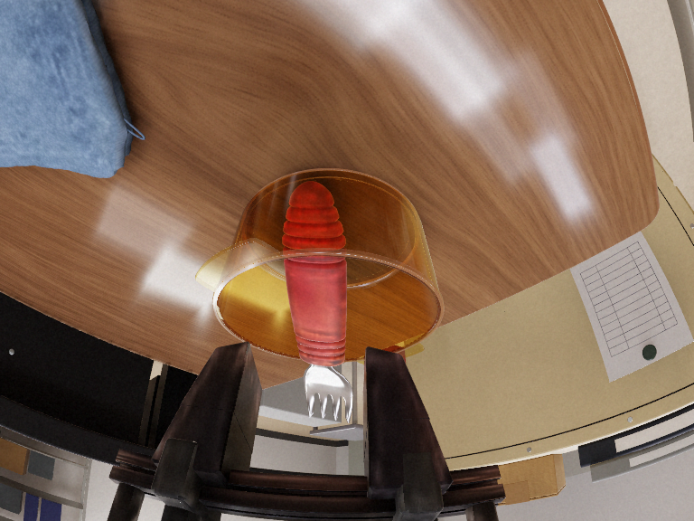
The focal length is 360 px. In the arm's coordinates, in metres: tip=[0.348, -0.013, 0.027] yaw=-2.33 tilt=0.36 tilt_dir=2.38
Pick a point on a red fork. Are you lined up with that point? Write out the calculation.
Red fork: at (313, 324)
Going straight down, the gripper lands at: (315, 273)
Offset right in the image ~ -0.002 m
Offset up in the image ~ -0.021 m
Image right, in the arm's axes = (cos(yaw), sin(yaw)) = (cos(-2.33), sin(-2.33)) = (-0.688, -0.725)
Image up, in the arm's axes = (-sin(yaw), cos(yaw)) = (0.725, -0.688)
Move = offset right * image right + offset up * image up = -0.002 * (-0.688, -0.725) + (-0.021) * (0.725, -0.688) = (-0.014, 0.016) m
Target = tip + move = (0.348, -0.013) + (-0.014, 0.016) = (0.334, 0.003) m
Distance to move = sqrt((-0.014)**2 + 0.016**2) = 0.021 m
Lined up (within 0.02 m)? 0.021 >= 0.02, so no
